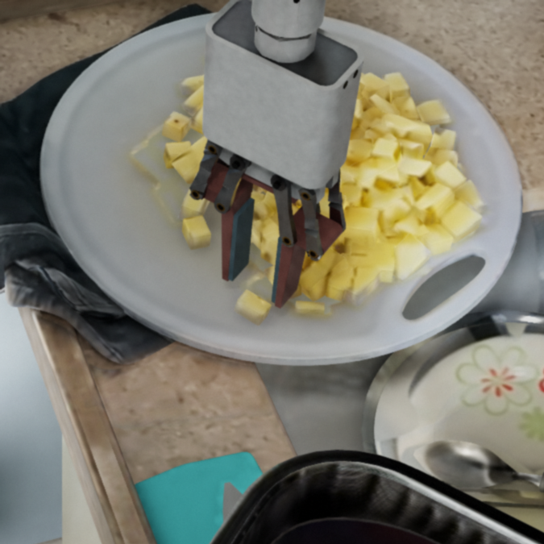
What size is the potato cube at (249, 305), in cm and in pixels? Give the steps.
True span ~ 2.2 cm
Edges: (238, 299), (266, 316)
Span in pixels = sqrt((266 - 238)**2 + (316 - 299)**2) = 33 px
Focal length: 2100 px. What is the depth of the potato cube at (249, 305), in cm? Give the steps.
Distance from the camera = focal length * true span / span in pixels = 2100 * 2.2 / 33 = 140.0 cm
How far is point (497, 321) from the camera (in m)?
1.515
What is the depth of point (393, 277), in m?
1.379
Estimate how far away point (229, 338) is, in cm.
133.0
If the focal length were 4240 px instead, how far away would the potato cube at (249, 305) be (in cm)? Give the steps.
Distance from the camera = focal length * true span / span in pixels = 4240 * 2.2 / 33 = 282.7 cm
